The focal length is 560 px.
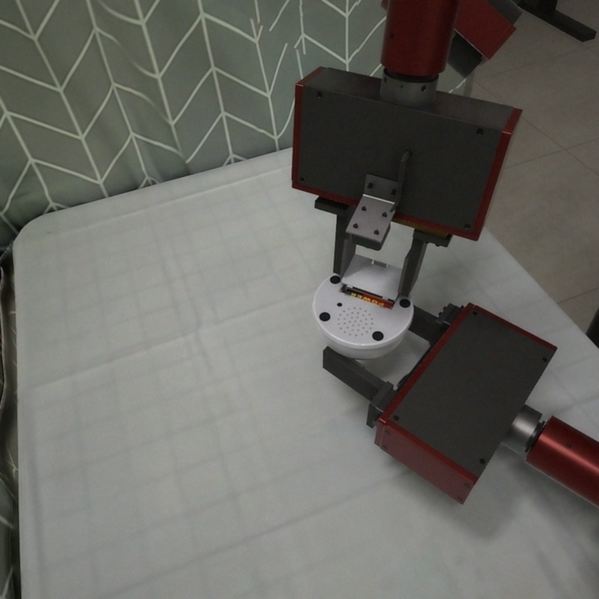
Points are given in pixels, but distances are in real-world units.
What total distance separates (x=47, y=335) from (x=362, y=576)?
447 millimetres

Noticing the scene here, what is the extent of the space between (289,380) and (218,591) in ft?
0.696

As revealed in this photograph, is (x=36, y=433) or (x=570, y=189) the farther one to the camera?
(x=570, y=189)

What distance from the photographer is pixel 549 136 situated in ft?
6.932

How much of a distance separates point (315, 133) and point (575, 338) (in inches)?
15.13

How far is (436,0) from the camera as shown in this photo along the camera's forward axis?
12.65 inches

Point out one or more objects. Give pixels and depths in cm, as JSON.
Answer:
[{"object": "white battery cover", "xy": [358, 271], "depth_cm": 48.5}]

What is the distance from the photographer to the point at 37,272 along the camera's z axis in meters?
0.738

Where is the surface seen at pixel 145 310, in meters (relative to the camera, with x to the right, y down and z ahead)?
(-0.188, 0.013, 0.677)

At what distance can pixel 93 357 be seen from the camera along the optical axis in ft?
2.084

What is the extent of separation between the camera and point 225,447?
547 mm

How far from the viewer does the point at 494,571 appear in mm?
454

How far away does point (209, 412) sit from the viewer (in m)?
0.575

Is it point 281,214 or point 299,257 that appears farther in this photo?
point 281,214

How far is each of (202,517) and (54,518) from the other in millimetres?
138

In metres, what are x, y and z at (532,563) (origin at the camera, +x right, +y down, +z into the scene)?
(0.192, 0.217, 0.456)

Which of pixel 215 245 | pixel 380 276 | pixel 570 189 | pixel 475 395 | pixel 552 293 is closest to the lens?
pixel 475 395

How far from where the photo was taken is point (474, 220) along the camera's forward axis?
388 mm
